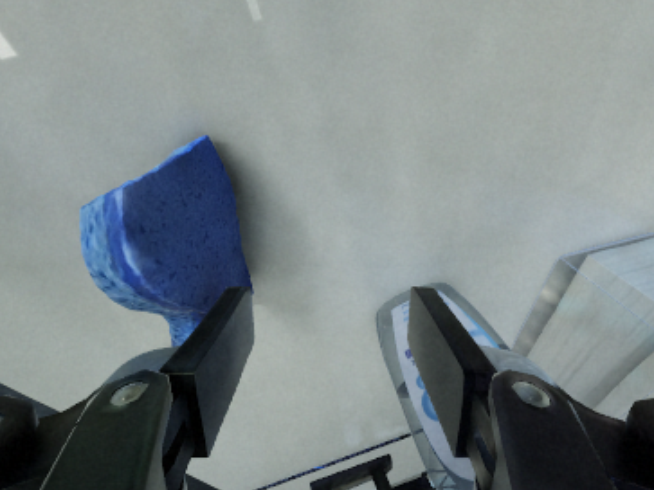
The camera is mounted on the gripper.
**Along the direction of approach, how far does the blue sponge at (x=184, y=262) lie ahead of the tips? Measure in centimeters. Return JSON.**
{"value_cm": 1.4}

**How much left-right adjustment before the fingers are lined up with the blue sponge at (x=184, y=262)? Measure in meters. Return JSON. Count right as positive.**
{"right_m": -0.056}

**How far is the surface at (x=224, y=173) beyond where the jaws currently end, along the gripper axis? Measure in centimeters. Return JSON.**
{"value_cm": 5.7}

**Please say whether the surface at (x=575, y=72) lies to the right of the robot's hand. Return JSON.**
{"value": true}

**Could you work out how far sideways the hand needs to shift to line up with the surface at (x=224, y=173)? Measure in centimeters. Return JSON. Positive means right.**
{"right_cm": -5.4}

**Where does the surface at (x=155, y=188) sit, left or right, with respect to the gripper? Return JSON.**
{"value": "left"}

